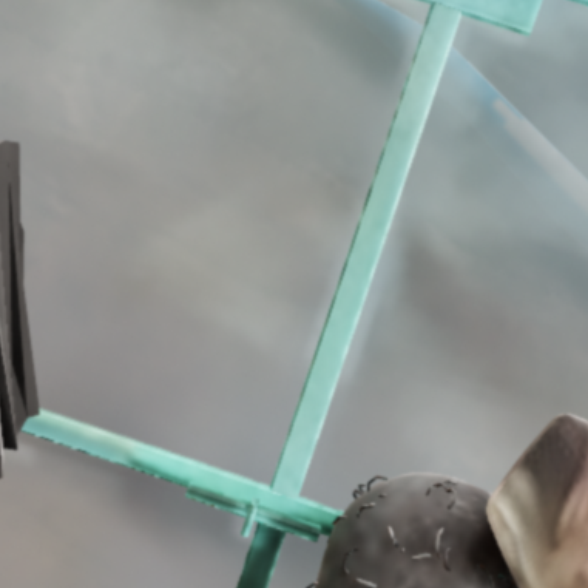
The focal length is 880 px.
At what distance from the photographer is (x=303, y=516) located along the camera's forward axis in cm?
17.1

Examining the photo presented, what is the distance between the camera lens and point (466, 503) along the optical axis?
141 mm

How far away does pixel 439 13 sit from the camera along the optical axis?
0.153 metres

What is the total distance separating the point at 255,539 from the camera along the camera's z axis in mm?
172

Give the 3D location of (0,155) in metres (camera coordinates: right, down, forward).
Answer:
(-0.026, -0.012, 0.077)

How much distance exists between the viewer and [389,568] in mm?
137

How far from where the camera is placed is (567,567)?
0.445 feet

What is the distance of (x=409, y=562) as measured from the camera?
0.446 feet

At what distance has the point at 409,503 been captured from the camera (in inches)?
5.58

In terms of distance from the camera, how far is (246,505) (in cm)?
17.0
